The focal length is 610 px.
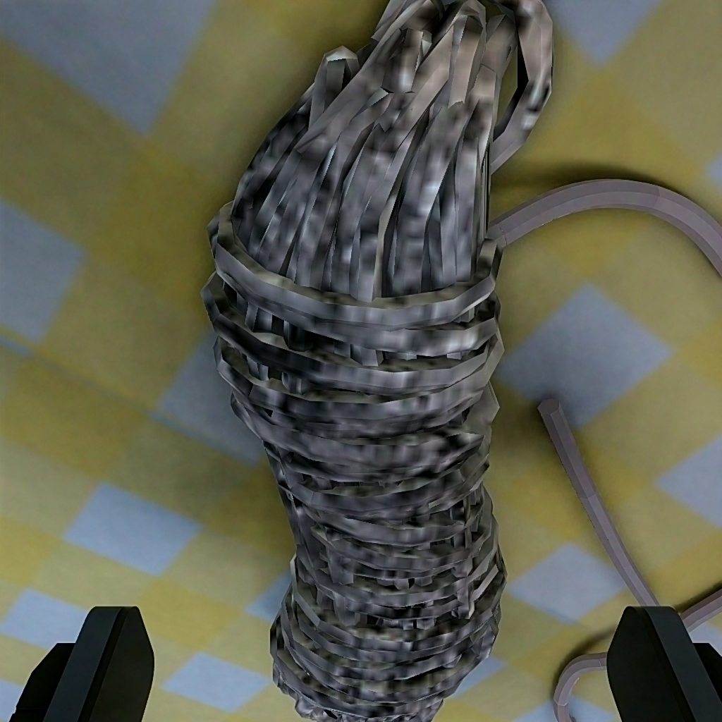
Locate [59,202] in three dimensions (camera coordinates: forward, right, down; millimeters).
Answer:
(113, -56, -29)

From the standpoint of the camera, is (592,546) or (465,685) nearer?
(592,546)

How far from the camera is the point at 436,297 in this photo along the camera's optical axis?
8.8 centimetres

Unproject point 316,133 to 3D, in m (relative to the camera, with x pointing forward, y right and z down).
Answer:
(0.082, -0.006, -0.031)

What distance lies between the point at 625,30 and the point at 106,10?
0.270 ft

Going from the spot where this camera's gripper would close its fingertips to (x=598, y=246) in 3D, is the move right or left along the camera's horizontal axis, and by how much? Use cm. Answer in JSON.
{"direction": "right", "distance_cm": 4.2}

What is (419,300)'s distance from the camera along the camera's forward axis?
0.088m

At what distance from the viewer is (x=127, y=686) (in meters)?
0.101

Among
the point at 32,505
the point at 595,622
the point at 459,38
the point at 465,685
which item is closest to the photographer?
the point at 459,38

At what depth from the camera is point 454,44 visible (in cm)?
7.7

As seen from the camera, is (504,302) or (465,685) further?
(465,685)

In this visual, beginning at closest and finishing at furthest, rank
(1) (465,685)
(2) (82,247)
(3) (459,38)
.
(3) (459,38)
(2) (82,247)
(1) (465,685)

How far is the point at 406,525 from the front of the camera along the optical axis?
0.110 meters

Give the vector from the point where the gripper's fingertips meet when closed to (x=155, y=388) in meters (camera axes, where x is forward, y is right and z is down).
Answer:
(0.022, -0.050, -0.040)

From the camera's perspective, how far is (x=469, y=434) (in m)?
0.101

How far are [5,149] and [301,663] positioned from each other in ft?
0.407

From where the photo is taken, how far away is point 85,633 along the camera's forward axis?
0.098 meters

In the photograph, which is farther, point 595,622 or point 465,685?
point 465,685

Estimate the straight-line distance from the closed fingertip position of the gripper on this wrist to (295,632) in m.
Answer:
0.037

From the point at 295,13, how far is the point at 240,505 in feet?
0.372

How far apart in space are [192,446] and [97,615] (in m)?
0.050

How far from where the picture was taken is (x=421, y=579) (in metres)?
0.120

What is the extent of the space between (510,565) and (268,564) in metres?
0.068

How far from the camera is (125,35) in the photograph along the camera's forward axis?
0.319 ft

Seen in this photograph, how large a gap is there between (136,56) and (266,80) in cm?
2.1

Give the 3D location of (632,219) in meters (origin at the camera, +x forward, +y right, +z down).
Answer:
(0.114, 0.051, -0.027)

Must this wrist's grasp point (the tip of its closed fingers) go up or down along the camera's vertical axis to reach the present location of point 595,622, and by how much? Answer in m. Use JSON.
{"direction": "down", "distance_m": 0.034}
